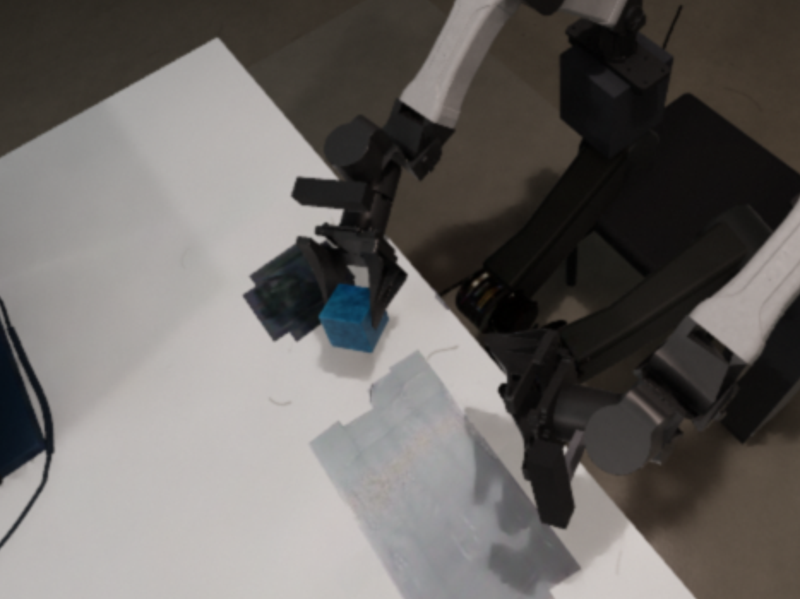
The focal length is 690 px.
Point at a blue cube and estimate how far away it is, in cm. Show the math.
Location: (350, 324)
Endpoints: (325, 305), (381, 333)
Size in pixels = √((381 - 325)² + (333 - 305)²) = 63 px
Physical size ≈ 7.9 cm
Depth = focal length · physical size / size in pixels = 690 · 7.9 / 63 = 86.5 cm
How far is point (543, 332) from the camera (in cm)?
69.9
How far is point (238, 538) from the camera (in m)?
0.857
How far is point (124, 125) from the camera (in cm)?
122.7
